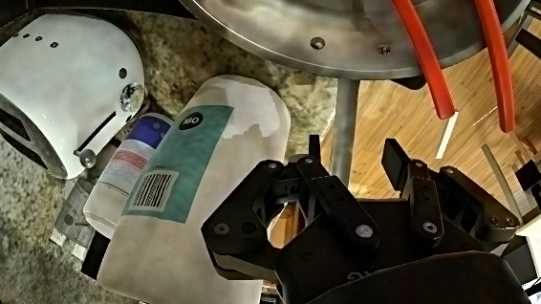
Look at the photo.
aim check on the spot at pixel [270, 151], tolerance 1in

No

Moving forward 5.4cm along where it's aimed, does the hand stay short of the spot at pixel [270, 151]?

Yes

